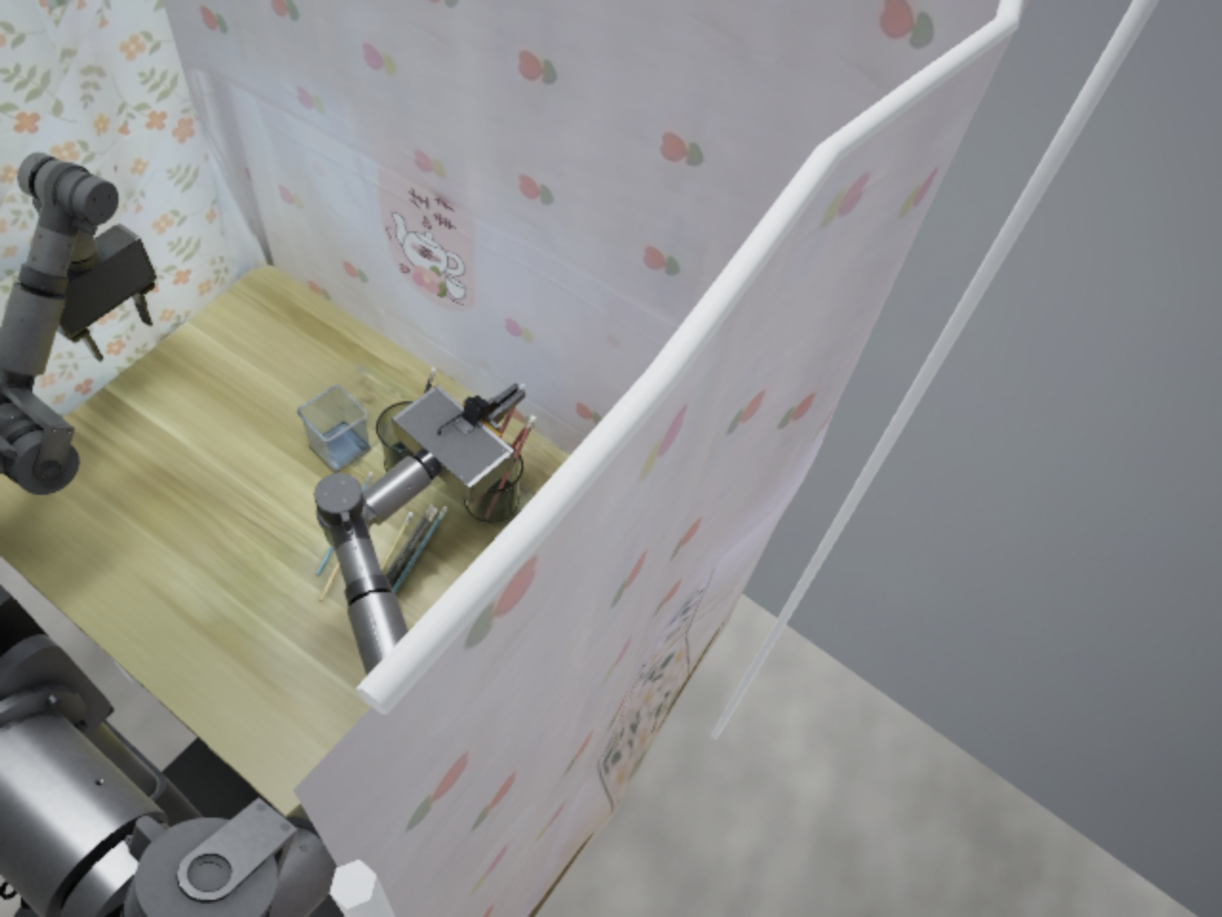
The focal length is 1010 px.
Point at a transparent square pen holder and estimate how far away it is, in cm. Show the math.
Location: (331, 409)
Edge pixels: (316, 395), (357, 458)
Size in pixels = sqrt((357 - 316)^2 + (458 - 395)^2) = 75 px
Physical size ≈ 11.8 cm
Distance from the camera = focal length * physical size / size in pixels = 1010 * 11.8 / 75 = 158.9 cm
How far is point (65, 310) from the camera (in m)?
1.354
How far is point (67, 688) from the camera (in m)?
0.814
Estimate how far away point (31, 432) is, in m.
1.218
